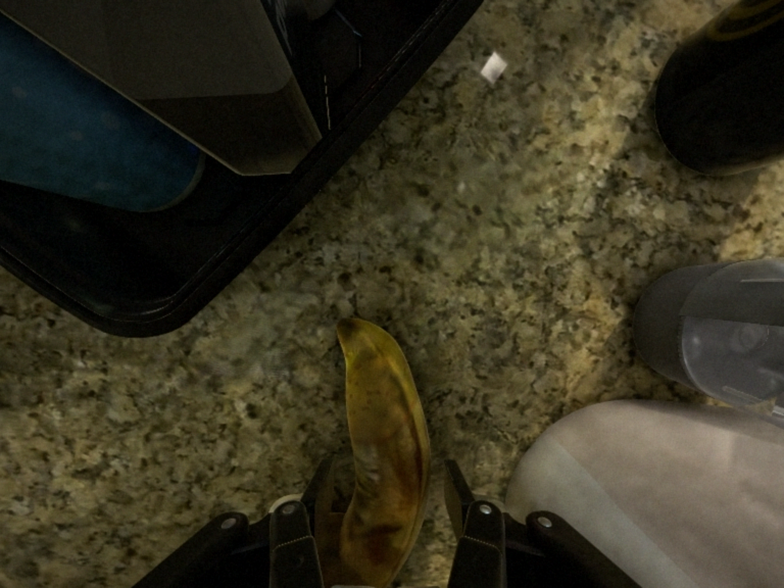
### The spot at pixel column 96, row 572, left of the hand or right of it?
It's left for the spot at pixel column 96, row 572.

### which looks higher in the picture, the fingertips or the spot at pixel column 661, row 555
The fingertips are higher in the picture.

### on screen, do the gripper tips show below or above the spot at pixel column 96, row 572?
The gripper tips appear above the spot at pixel column 96, row 572 in the camera image.

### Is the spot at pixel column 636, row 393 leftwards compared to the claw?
no

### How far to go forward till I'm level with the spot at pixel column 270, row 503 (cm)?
The spot at pixel column 270, row 503: 1.8 cm.

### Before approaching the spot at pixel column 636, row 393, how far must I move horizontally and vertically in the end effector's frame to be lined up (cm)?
Shift 15.6 cm right and 3.9 cm up.

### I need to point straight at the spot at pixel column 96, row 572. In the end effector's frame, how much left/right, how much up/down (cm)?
Move 17.7 cm left and 6.7 cm down.

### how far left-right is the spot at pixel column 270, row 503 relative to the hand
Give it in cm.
It comes to 7.3 cm left.

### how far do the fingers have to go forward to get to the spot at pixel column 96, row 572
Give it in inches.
Estimated 0.9 in.

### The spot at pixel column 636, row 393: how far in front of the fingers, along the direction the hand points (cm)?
Looks like 1.3 cm.

